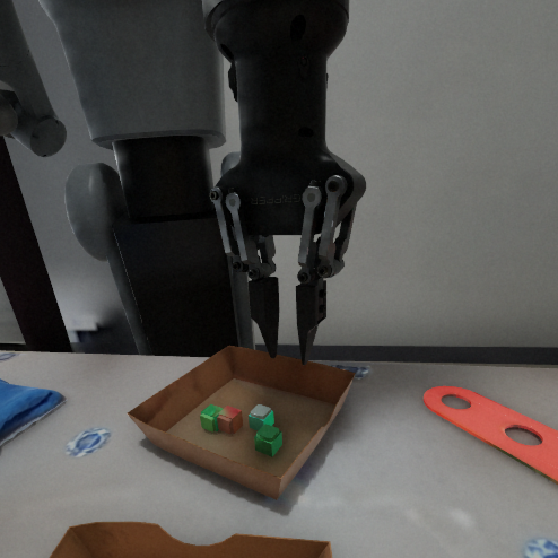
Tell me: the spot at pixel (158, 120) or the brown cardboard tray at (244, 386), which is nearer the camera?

The brown cardboard tray at (244, 386)

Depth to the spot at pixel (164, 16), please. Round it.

40 centimeters

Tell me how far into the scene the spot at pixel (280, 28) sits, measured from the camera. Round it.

17 centimeters

